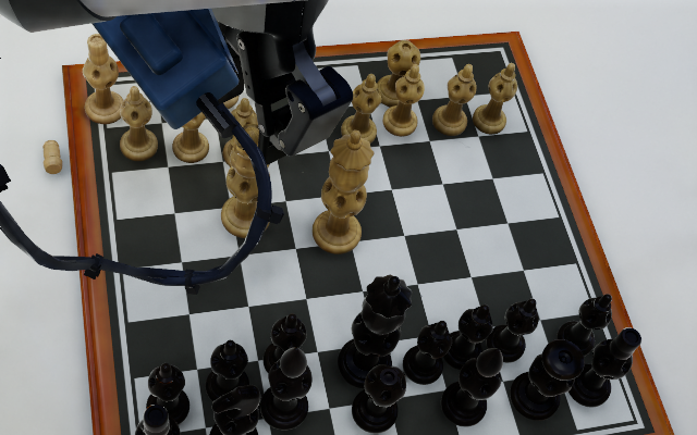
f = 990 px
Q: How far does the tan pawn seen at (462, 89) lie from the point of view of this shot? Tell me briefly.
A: About 28.6 inches.
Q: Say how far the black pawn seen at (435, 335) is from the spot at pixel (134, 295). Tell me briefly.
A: ~8.0 inches
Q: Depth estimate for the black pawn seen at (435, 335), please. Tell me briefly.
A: That's 24.1 inches.
